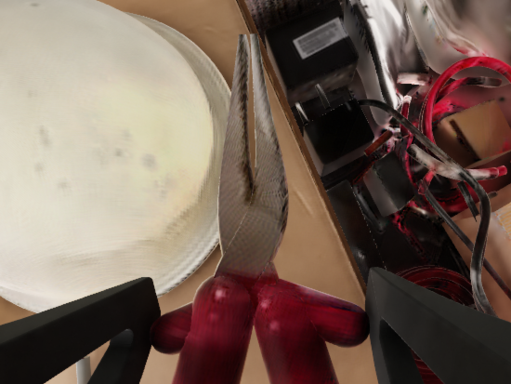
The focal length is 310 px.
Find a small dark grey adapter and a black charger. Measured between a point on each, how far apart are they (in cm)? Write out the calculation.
Small dark grey adapter: at (386, 192), depth ≈ 20.3 cm
Black charger: at (338, 126), depth ≈ 20.9 cm
Gap in the image plane ≈ 5.5 cm
Depth gap = 20.9 − 20.3 = 0.6 cm
Straight-line distance = √(gap in the image plane² + depth gap²) = √(5.5² + 0.6²) = 5.5 cm
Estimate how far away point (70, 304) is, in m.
0.060
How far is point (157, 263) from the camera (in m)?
0.123
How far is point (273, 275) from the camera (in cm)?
8.4
